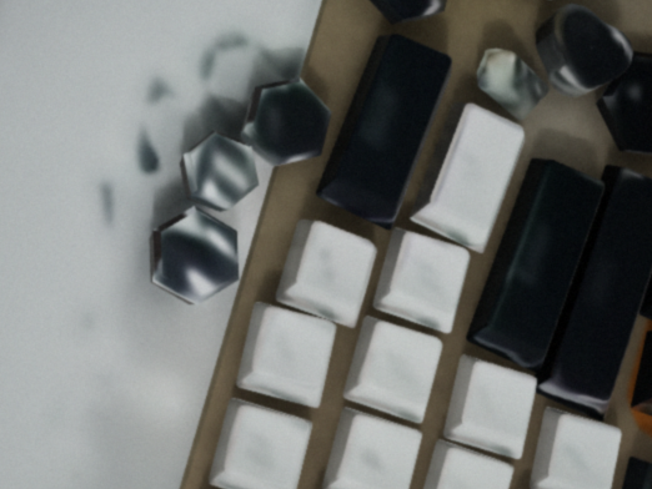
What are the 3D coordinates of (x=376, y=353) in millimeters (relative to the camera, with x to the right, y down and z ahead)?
(9, 20, 381)

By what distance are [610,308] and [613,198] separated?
0.87 inches

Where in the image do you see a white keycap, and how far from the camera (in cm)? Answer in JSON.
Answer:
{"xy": [381, 445], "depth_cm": 37.8}

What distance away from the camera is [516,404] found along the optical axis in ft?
1.27

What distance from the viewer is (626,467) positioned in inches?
15.87

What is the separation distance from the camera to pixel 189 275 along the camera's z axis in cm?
37.3

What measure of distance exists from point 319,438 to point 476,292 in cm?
4.3

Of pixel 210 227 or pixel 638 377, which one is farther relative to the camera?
pixel 638 377

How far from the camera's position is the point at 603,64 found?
404mm

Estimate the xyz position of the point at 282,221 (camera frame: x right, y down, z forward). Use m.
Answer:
(-0.008, -0.004, 0.390)

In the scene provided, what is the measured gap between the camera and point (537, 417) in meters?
0.40

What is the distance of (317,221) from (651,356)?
7.4cm

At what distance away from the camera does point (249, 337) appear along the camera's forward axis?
14.99 inches

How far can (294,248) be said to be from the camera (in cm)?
38.5

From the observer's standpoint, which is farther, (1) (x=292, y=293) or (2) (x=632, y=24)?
(2) (x=632, y=24)

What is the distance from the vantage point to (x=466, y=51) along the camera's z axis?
40.8 cm

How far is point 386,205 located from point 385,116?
0.055 ft
